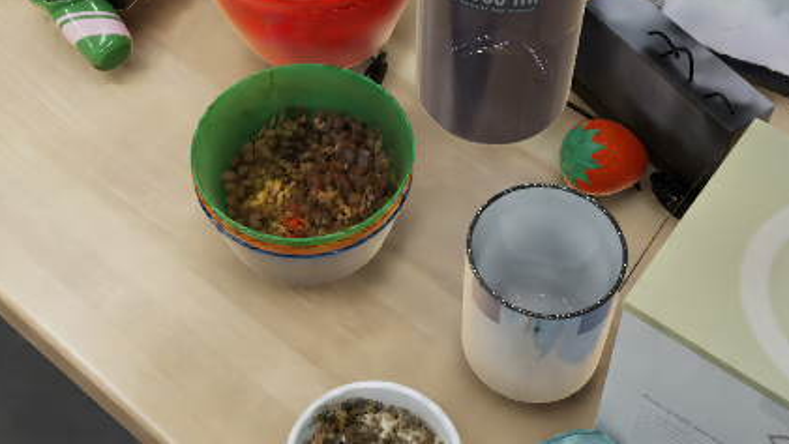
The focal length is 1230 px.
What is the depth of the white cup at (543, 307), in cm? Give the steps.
Actual size ≈ 11.0 cm
Endpoints: (538, 402), (550, 183)
Apparent size = √((550 - 538)² + (402 - 183)²) = 219 px
Depth = focal length × actual size / apparent size = 1230 × 11.0 / 219 = 61.8 cm
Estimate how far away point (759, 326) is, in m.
0.472
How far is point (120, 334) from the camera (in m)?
0.660
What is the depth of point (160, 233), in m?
0.699
